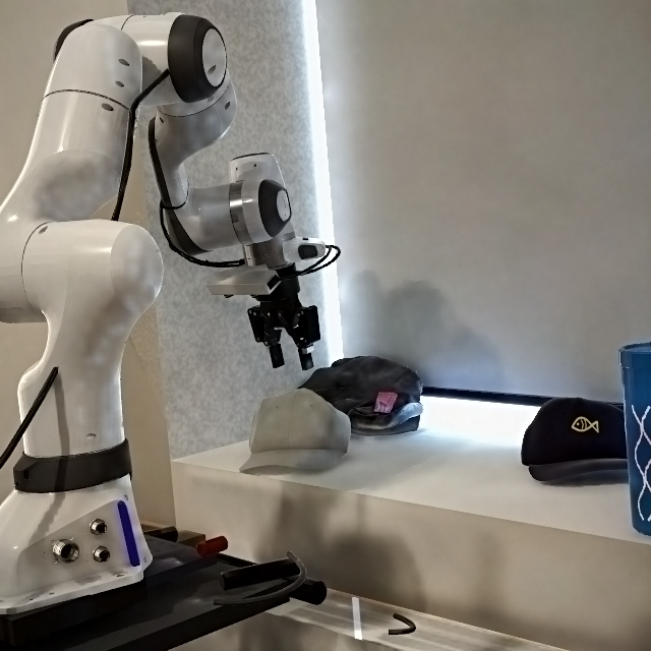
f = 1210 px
### What distance is the grey cap seen at (314,437) from the camera at in centimetres?
191

### Straight-line distance, pixel (102,355) to pixel (3,491) in centimetres?
126

### Based on this photo, what's the distance between the grey cap seen at (314,437) and pixel (50,246) in centimetres?
75

### How far is the black cap seen at (566,432) from me, looking through this camera in centimetres?
173

### How far off is pixel (3,491) from whoever took this picture in centimetres?
244

### Which lies at a shorter distance from the camera: pixel (129,389) or pixel (86,387)?
pixel (86,387)

### I want to know how far pixel (50,246) is from the camera. Measure in centimetres.
127

